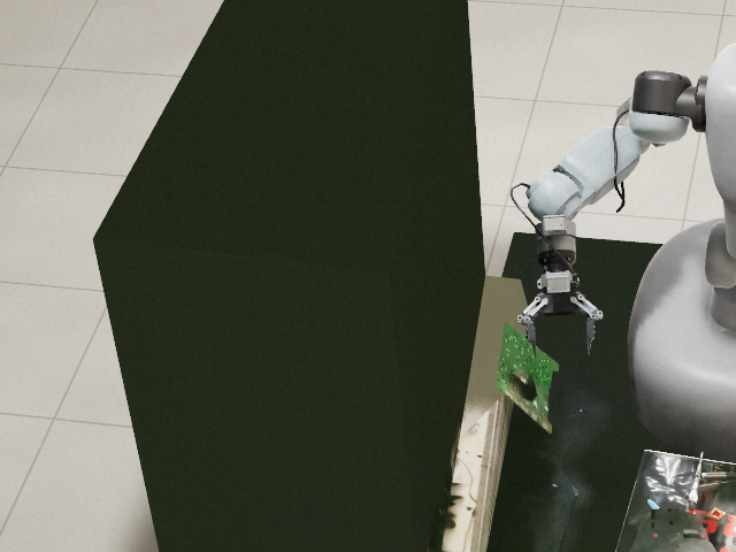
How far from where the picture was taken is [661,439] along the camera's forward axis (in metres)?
4.312

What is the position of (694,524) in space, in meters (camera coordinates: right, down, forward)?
(0.580, 0.443, 3.977)

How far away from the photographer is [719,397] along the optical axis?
415.6 centimetres

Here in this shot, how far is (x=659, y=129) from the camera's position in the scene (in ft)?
12.839

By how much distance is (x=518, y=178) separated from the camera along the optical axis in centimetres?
508.4

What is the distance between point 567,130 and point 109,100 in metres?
1.125

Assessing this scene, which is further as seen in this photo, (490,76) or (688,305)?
(490,76)

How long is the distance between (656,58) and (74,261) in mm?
1495

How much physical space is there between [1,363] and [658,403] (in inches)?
56.10

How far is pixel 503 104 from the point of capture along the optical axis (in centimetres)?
530.4

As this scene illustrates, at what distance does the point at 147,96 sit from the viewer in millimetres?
5450

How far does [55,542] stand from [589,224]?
1398 mm

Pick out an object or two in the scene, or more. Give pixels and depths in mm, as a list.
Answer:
- green circuit board [528,382]: 4479 mm

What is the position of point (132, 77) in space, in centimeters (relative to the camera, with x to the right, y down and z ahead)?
(-58.1, -49.0, 551.4)

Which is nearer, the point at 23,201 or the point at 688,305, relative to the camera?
the point at 688,305

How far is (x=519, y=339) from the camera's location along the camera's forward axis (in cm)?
453.5

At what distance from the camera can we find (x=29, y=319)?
4855 millimetres

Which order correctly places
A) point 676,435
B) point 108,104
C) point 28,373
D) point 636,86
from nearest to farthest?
point 636,86, point 676,435, point 28,373, point 108,104
